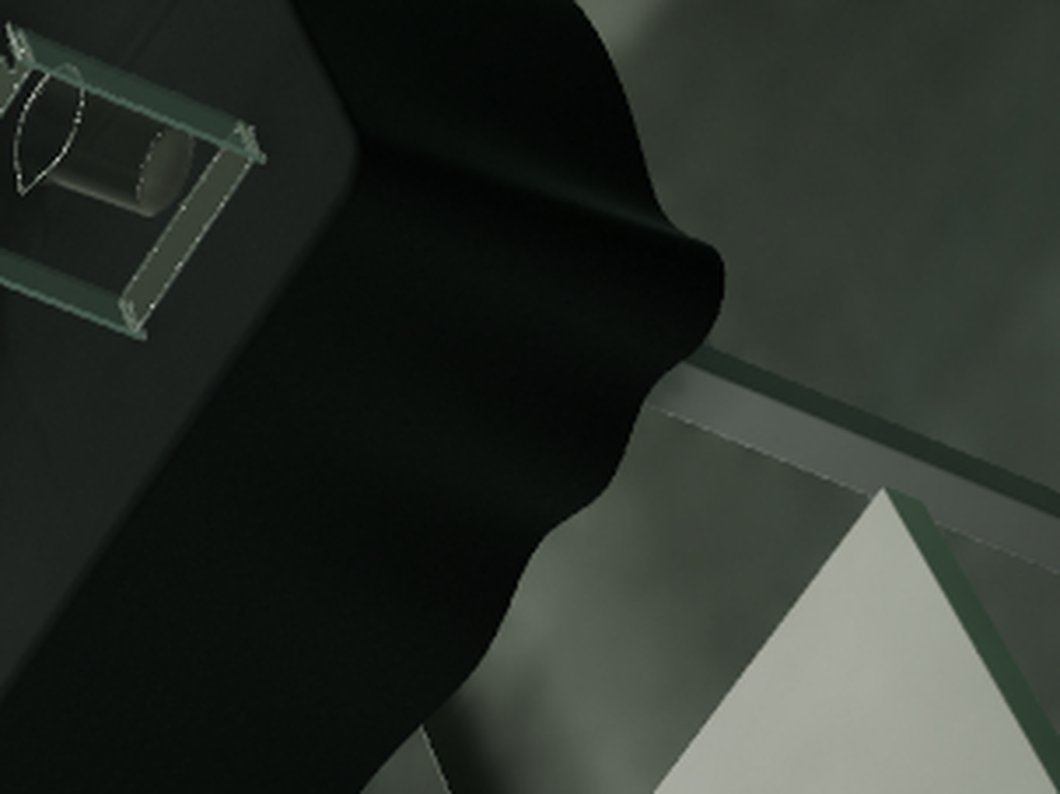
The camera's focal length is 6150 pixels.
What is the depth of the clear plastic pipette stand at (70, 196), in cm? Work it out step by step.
Physical size ~ 16.1 cm
Edge pixels: (29, 296), (124, 70)
Size in the image = sqrt((124 - 29)**2 + (296 - 70)**2) = 245 px
Distance = focal length * physical size / size in the image = 6150 * 16.1 / 245 = 404.1 cm
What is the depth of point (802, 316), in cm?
465.0
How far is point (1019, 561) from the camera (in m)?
4.309
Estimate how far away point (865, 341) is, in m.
4.567
